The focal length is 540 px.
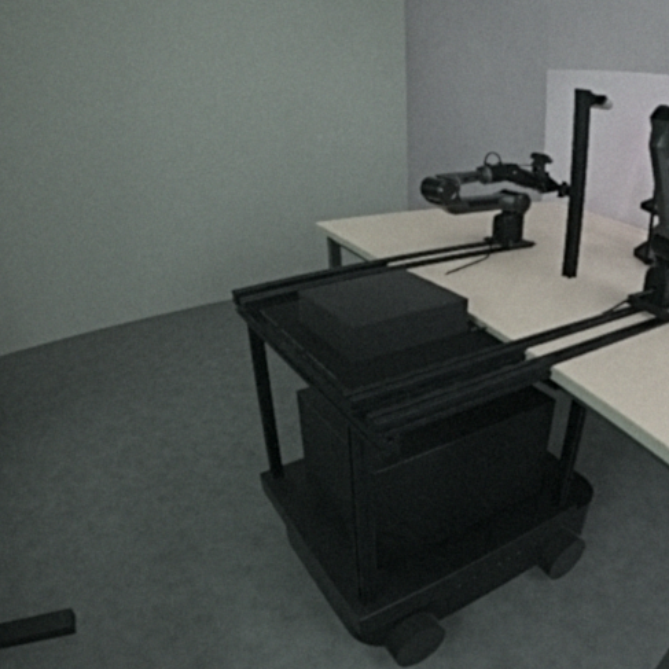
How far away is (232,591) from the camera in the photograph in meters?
1.35

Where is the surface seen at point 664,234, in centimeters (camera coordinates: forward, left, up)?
(99.8, -69.8, 23.7)

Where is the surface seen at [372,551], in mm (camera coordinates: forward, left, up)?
(947, -70, -404)

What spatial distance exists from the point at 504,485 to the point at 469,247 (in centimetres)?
70.2

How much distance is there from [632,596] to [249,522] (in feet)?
3.85

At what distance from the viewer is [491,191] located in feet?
9.06

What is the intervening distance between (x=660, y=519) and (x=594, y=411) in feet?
3.17

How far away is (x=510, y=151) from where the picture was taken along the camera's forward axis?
2533 mm

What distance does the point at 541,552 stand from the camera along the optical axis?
1.27m

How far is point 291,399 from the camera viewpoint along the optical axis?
2283 millimetres

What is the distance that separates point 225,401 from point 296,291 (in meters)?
1.18

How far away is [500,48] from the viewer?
2.39 metres

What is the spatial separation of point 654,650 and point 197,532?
137.5cm

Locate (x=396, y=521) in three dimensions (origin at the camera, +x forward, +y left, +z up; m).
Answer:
(1.061, -0.126, -0.385)

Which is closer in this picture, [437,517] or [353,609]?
[353,609]

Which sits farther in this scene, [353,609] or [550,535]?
[550,535]

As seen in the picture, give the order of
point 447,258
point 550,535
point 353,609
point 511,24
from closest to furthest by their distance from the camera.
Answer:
1. point 353,609
2. point 550,535
3. point 447,258
4. point 511,24

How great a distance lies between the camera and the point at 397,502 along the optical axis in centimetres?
104.0

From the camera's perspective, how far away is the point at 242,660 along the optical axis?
3.743 feet

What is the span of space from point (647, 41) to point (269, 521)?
2178mm

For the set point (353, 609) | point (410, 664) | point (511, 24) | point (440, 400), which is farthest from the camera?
point (511, 24)

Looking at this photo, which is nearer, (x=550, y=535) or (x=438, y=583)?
(x=438, y=583)

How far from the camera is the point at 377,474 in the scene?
985mm
